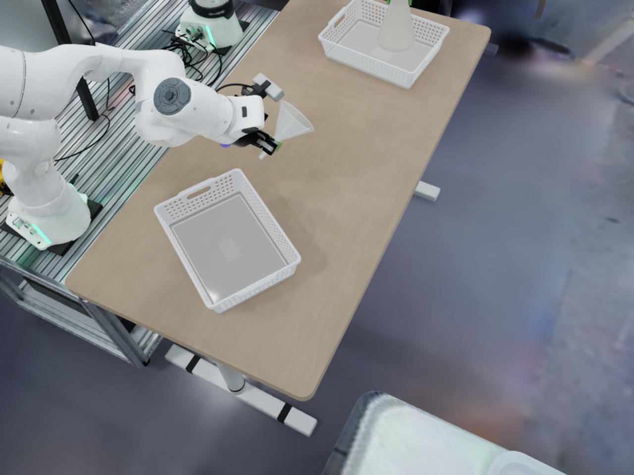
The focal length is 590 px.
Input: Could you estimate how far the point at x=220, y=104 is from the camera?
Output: The depth is 107.8 cm.
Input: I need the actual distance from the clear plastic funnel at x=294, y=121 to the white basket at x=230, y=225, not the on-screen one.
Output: The distance is about 28.3 cm.
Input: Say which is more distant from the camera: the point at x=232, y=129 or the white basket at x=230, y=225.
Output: The white basket at x=230, y=225, by depth.
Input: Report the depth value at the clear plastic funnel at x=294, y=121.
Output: Around 129.5 cm.
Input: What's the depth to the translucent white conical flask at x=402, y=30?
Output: 148.2 cm from the camera.
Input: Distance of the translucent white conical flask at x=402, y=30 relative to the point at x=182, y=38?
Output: I'd say 79.8 cm.
